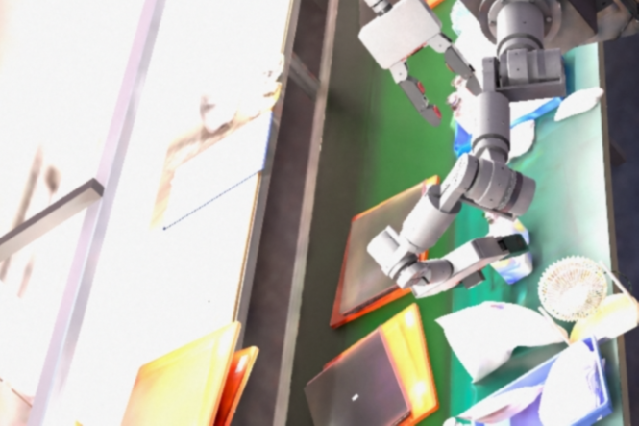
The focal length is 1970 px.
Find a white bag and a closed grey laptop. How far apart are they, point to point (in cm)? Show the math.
White bag: at (475, 338), depth ≈ 389.9 cm
Closed grey laptop: at (346, 388), depth ≈ 436.9 cm
Difference across the image ≈ 27.9 cm
Depth difference = 436.9 - 389.9 = 47.0 cm
Total distance = √(difference across the image² + depth difference²) = √(27.9² + 47.0²) = 54.7 cm
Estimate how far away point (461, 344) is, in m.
3.919
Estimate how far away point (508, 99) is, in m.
3.807
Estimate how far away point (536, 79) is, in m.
3.794
